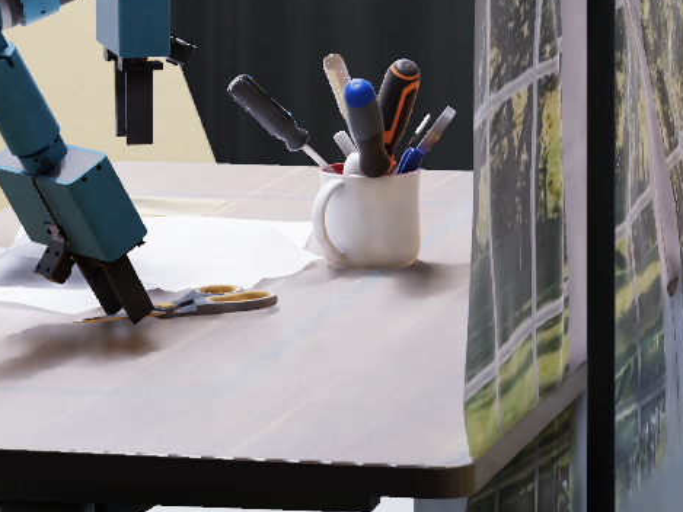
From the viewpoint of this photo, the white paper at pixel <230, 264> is 4.39 meters away.
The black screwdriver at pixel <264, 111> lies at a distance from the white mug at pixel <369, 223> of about 0.14 meters.
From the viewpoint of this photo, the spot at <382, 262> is 4.42 meters away.
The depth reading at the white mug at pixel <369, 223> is 4.41 meters.
